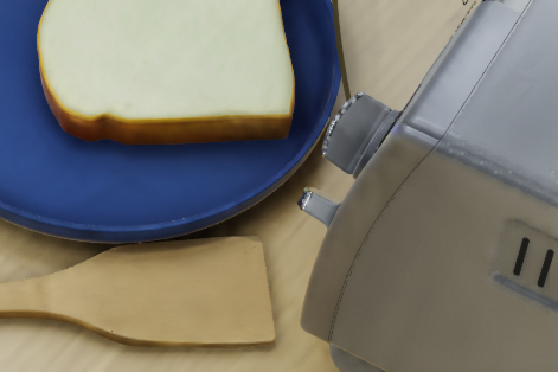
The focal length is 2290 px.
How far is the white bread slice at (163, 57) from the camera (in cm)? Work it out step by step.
Actual size: about 13.3 cm
Edge pixels: (39, 65), (289, 49)
Apparent size = sqrt((289 - 39)^2 + (65 - 49)^2) = 251 px
Depth = focal length * actual size / apparent size = 2290 * 13.3 / 251 = 121.3 cm
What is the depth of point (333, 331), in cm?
103.4
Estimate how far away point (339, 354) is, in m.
1.061
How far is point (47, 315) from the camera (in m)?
1.125
